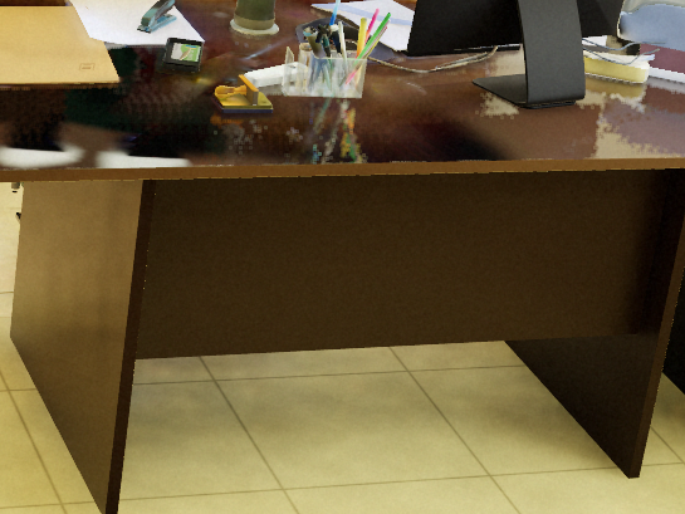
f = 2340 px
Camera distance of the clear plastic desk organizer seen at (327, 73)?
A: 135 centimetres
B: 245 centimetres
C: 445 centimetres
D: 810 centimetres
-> C
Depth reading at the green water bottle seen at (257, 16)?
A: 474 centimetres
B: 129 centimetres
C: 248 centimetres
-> A
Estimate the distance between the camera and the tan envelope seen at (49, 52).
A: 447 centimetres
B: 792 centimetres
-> A
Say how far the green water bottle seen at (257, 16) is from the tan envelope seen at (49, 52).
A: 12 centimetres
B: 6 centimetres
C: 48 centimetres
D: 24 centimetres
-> C
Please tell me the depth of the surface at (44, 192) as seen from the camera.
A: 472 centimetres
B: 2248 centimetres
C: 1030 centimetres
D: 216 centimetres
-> A
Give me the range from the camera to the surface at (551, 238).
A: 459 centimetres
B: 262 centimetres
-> A
